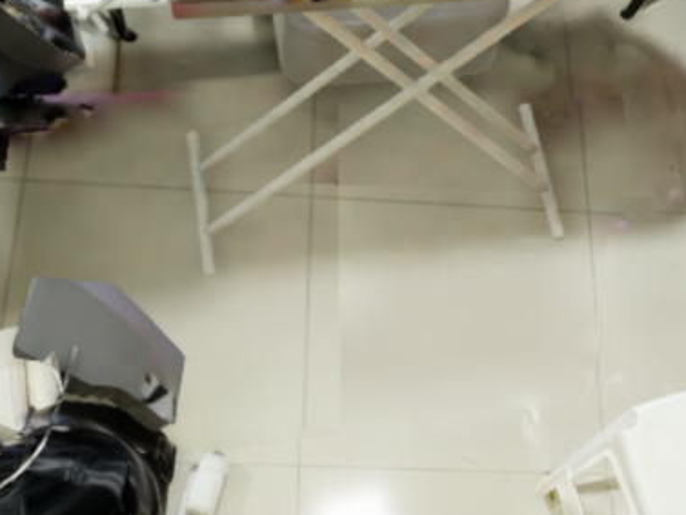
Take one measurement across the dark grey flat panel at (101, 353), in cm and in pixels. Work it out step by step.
Actual size ~ 20.0 cm
Edges: (82, 398), (127, 296)
Size in pixels = sqrt((127 - 82)**2 + (398 - 296)**2) = 111 px
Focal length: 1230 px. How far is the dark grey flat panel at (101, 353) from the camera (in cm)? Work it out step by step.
Depth = focal length * actual size / size in pixels = 1230 * 20.0 / 111 = 221.6 cm
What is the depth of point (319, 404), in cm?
240.5
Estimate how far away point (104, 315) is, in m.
2.14
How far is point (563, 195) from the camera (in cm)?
267.1
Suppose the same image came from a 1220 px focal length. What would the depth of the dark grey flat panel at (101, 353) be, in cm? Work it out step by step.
Depth = focal length * actual size / size in pixels = 1220 * 20.0 / 111 = 219.8 cm
